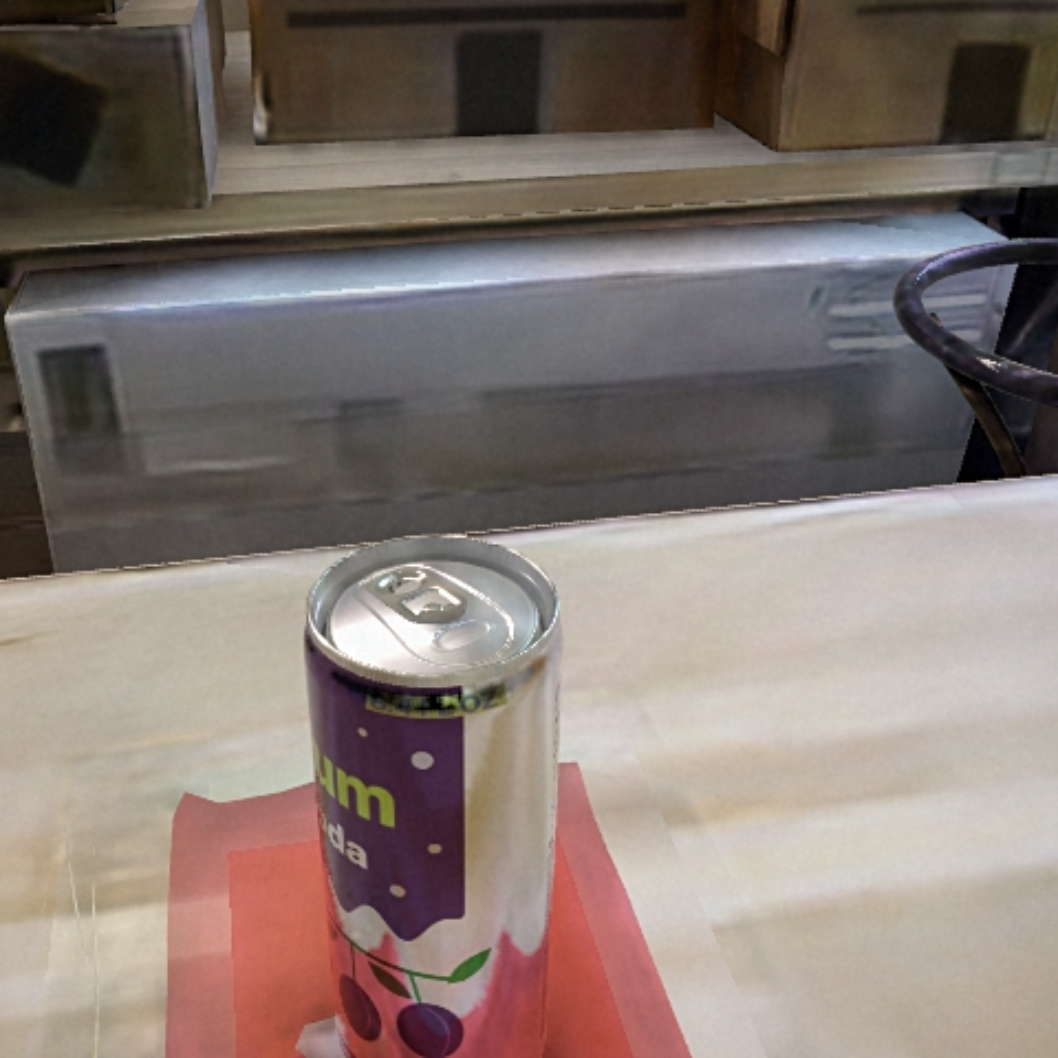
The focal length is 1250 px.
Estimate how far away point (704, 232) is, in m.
1.12
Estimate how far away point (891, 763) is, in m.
0.41
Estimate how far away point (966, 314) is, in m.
1.11
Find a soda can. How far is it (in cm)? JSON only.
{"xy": [417, 783], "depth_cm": 24.1}
